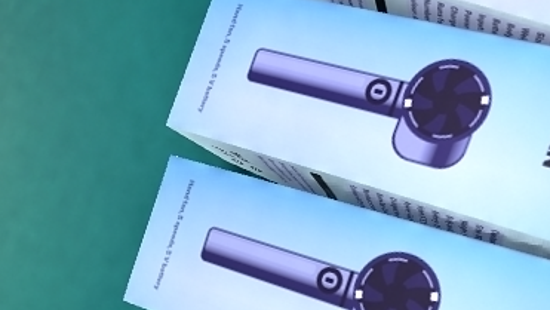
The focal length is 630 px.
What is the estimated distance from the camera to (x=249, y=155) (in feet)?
0.788

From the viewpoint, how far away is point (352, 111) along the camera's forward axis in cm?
22.1

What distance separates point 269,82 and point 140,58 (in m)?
0.120

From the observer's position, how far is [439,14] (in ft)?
0.740

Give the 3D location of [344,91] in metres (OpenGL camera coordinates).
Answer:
(0.025, 0.022, -0.223)

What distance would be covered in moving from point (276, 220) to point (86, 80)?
0.167 meters

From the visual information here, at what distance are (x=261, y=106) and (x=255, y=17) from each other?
35 mm

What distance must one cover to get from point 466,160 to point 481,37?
0.134ft

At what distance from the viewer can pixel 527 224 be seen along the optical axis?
0.193 m

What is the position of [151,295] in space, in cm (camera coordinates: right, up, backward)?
(-4.7, -5.4, -23.7)

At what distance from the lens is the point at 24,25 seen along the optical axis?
0.366m

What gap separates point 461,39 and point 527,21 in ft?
0.069

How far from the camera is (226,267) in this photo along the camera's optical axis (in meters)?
0.228

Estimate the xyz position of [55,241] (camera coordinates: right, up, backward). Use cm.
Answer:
(-11.5, -4.6, -33.2)

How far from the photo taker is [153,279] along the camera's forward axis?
23.8 cm

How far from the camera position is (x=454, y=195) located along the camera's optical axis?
0.202 metres

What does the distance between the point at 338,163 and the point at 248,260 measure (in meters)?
0.048

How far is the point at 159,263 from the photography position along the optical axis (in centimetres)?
23.9
